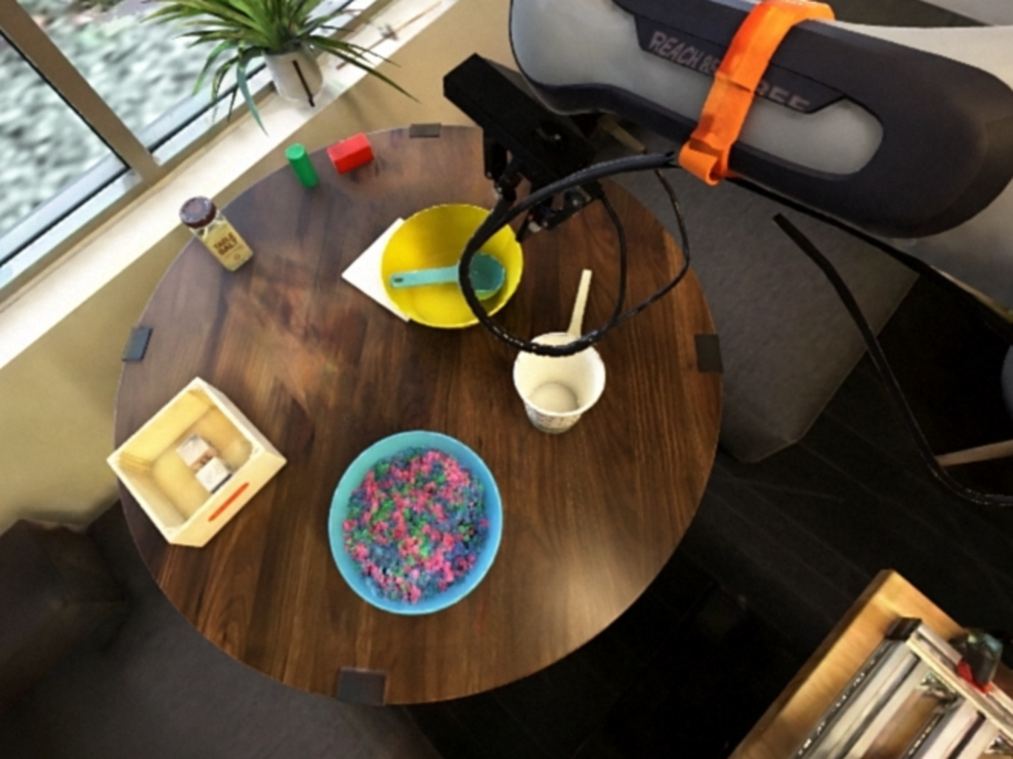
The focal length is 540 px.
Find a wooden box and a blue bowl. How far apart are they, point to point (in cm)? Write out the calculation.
Wooden box: at (164, 477), depth ≈ 64.1 cm
Blue bowl: at (367, 460), depth ≈ 57.1 cm
Difference across the image ≈ 25.7 cm
Depth difference = 64.1 - 57.1 = 7.0 cm
Distance = √(difference across the image² + depth difference²) = √(25.7² + 7.0²) = 26.6 cm
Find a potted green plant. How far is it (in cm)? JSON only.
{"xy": [240, 12], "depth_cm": 96.6}
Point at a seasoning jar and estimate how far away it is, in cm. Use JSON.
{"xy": [216, 240], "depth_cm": 70.4}
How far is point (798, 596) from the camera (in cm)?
141.9
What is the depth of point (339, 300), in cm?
72.4
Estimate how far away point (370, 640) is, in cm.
55.1
